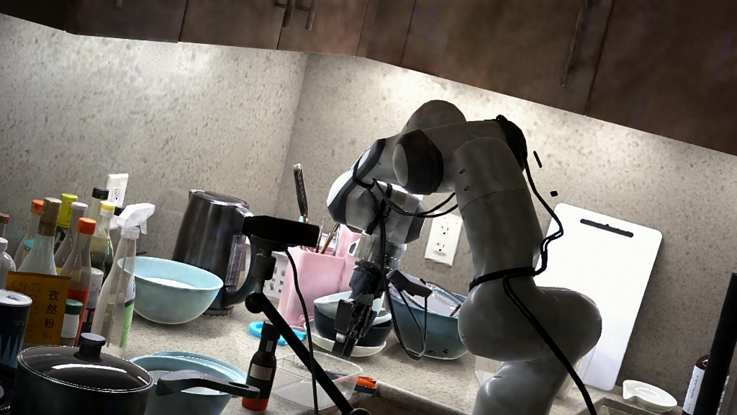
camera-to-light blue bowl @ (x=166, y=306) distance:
2.99 m
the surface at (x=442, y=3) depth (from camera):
3.22 m
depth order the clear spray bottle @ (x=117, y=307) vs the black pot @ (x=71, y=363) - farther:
The clear spray bottle
